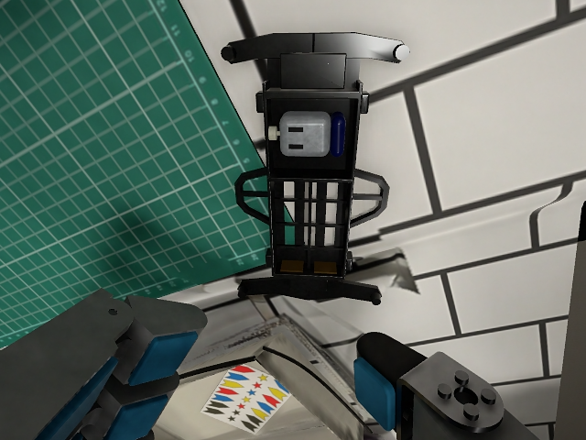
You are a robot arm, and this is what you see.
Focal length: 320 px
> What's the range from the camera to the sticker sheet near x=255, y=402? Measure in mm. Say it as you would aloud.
three hundred fourteen millimetres
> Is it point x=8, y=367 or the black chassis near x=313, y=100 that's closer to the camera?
point x=8, y=367
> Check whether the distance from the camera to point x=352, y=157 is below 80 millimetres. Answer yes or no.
no
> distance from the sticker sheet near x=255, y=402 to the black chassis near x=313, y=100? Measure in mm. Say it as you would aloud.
two hundred ninety-four millimetres
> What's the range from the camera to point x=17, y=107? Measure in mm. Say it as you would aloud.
one hundred fifty-four millimetres
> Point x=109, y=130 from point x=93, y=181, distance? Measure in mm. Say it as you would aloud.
thirty-two millimetres
